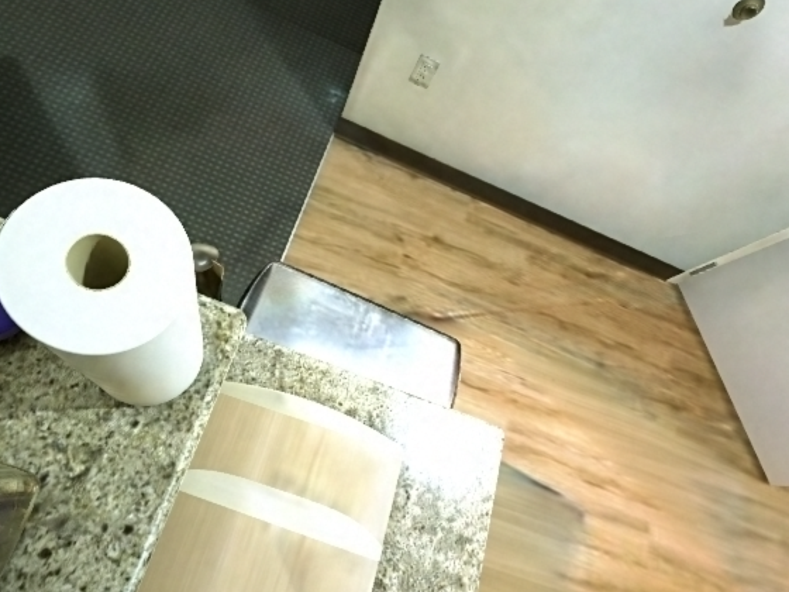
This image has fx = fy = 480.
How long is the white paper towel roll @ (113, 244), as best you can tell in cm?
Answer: 20.3
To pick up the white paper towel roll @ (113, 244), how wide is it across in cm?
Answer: 12.8
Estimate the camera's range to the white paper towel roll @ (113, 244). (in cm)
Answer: 35.2
